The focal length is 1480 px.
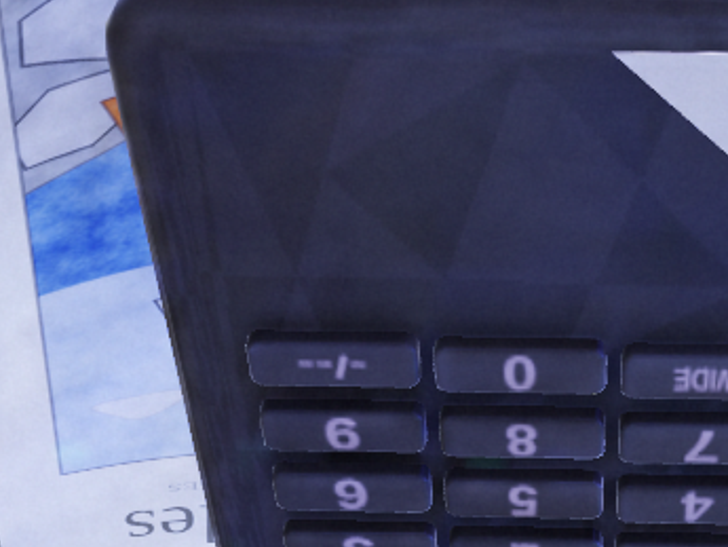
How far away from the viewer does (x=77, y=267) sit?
22.6 cm

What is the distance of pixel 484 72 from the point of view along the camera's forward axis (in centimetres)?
9.5

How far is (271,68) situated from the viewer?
0.319 feet

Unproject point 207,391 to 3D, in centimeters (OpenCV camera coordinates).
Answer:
(-1.2, 0.9, 11.8)

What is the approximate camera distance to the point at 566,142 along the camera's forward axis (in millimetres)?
98

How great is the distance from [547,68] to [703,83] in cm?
1.0

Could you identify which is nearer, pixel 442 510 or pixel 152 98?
pixel 152 98

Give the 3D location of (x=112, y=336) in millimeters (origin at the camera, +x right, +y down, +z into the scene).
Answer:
(-39, 10, 240)

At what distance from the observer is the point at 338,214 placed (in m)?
0.105

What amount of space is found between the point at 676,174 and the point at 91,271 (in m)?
0.143

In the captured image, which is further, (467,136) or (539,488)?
(539,488)

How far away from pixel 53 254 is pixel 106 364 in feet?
0.095

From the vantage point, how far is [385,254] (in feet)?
0.349

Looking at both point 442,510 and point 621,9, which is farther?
point 442,510

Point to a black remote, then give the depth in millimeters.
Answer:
(631, 484), 118 millimeters

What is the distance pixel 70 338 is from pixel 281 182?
0.141 meters

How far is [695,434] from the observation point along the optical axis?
0.370ft

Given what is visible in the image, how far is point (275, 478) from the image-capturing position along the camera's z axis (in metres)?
0.122
